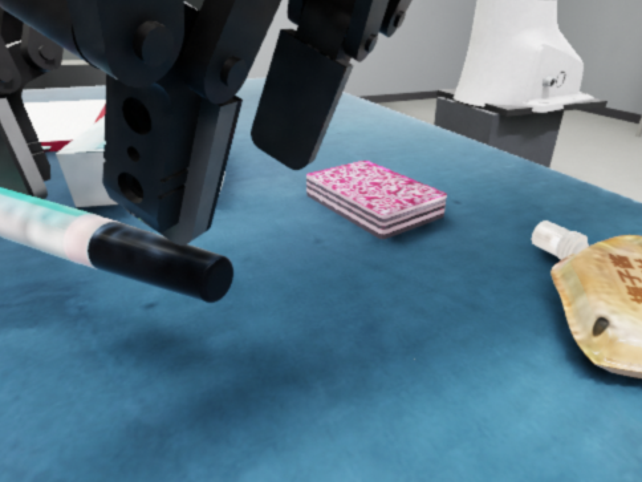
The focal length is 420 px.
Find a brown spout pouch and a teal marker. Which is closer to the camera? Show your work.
Brown spout pouch: pixel (617, 303), depth ~ 17.8 cm
Teal marker: pixel (37, 231), depth ~ 13.4 cm
Depths: 13.4 < 17.8
Answer: teal marker
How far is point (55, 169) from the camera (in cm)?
36.0
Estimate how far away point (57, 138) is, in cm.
40.0
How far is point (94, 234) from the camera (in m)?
0.13
